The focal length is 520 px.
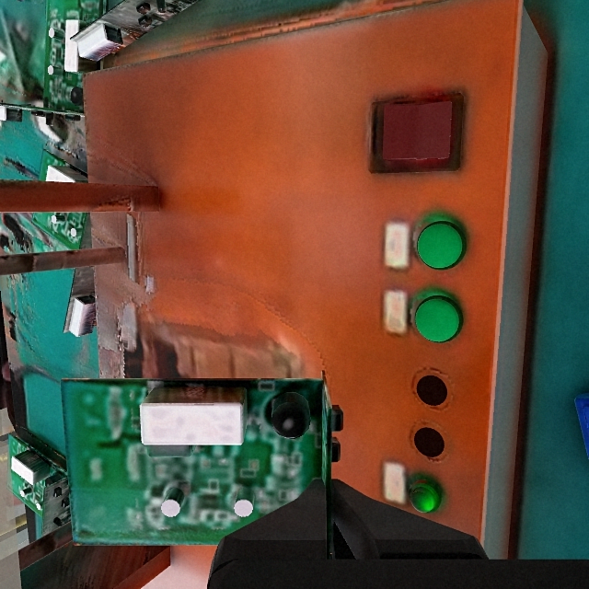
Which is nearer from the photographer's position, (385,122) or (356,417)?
(385,122)

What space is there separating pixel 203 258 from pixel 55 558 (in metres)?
0.168

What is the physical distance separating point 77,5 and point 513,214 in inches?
12.20

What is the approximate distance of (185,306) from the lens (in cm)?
23.7

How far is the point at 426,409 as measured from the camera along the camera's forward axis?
0.599 feet

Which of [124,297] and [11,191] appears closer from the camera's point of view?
[11,191]

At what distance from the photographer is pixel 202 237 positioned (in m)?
0.226

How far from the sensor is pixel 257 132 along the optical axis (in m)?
0.204

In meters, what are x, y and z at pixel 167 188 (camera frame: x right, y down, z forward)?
(-0.056, -0.047, 0.233)

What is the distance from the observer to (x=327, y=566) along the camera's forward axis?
3.39 inches

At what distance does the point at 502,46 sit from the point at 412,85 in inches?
1.10

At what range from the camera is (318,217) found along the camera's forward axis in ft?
0.639

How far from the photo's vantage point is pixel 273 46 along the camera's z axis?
195mm

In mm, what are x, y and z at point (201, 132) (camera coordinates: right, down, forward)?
(-39, -68, 219)

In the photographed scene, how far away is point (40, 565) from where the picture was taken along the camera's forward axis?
0.828 feet

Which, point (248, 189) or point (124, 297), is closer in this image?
point (248, 189)

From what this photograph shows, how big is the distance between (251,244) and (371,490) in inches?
4.20

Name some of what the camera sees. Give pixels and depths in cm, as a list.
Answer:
- circuit board (129, 29): 31.7 cm
